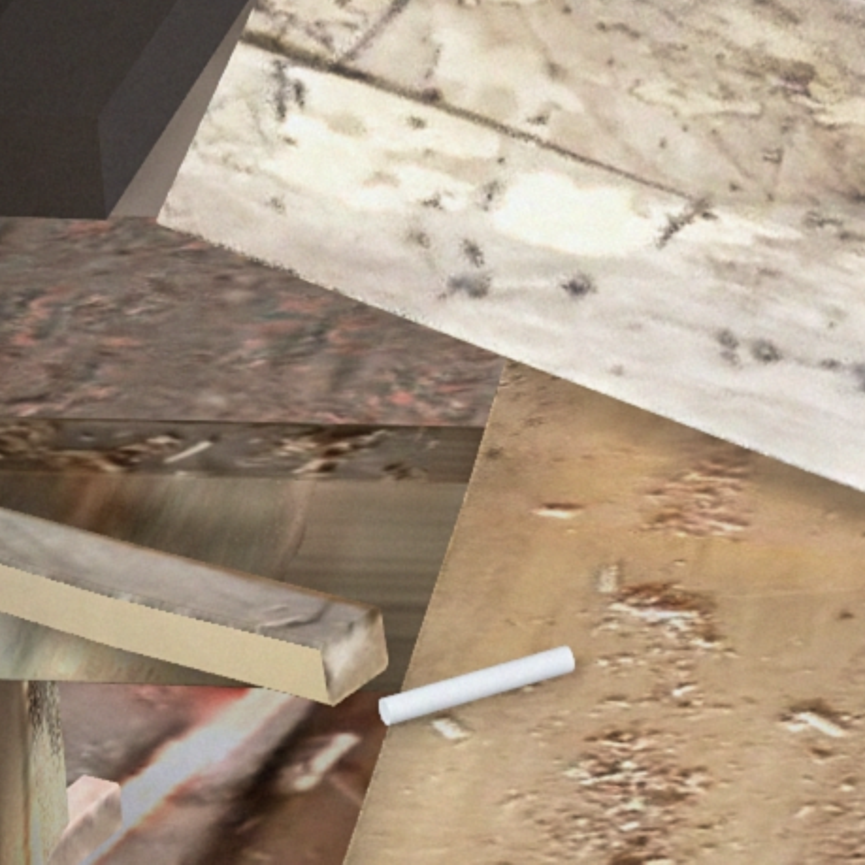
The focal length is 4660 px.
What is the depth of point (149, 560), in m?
1.46
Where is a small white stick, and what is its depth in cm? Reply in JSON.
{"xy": [460, 694], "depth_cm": 134.7}
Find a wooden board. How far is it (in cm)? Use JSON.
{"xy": [308, 622], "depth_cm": 140.9}
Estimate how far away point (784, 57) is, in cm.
137.8
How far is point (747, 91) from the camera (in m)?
1.38
